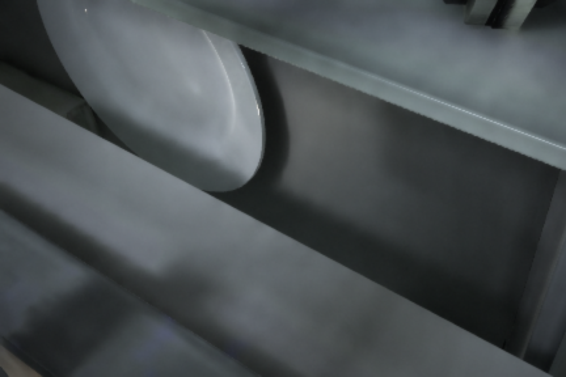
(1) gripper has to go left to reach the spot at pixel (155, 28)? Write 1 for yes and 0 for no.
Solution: 1
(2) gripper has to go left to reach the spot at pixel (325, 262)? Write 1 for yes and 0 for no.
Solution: 1
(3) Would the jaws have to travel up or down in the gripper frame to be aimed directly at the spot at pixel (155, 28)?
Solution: up
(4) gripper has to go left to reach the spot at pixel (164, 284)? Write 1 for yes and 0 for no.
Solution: 1
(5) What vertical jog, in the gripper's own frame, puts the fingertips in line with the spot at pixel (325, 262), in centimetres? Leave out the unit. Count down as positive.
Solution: 5.8
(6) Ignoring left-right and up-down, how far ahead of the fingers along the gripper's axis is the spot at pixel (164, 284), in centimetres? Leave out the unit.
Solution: 13.2
